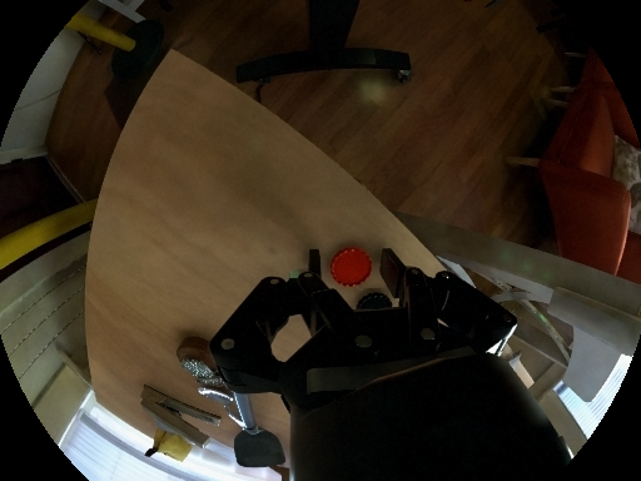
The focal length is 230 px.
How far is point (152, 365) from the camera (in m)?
0.23
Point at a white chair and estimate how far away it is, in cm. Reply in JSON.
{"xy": [576, 284], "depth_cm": 9.9}
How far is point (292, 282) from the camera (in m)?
0.13
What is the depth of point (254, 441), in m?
0.28
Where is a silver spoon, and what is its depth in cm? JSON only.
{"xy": [219, 398], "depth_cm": 24.4}
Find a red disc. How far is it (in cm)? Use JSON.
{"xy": [354, 266], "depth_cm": 17.3}
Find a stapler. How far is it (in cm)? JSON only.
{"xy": [153, 402], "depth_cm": 23.0}
